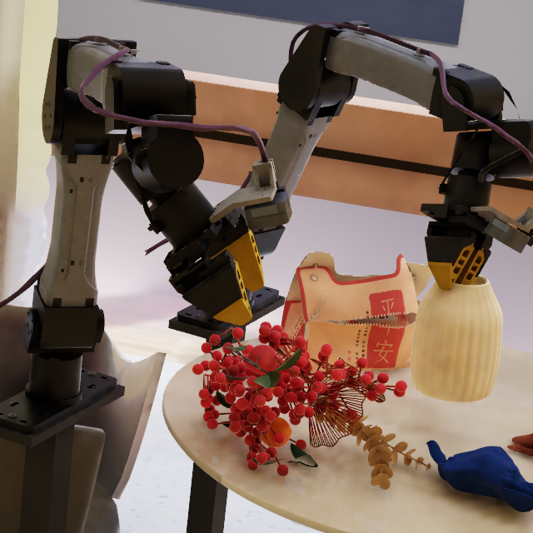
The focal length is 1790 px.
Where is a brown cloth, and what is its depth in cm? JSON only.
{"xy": [525, 444], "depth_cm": 225.5}
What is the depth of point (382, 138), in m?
2.658
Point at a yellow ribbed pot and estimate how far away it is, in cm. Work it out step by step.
Position in the image: (466, 332)
Opposite edges: (451, 401), (462, 284)
Span in the image = √((462 - 451)² + (401 - 284)²) = 118 px
True span ≈ 14.9 cm
Distance from the camera = focal length × true span / span in the image = 1790 × 14.9 / 118 = 226.0 cm
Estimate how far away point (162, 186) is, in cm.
170.7
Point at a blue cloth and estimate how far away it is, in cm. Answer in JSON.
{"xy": [500, 470], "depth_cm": 205.8}
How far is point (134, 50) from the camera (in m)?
1.876
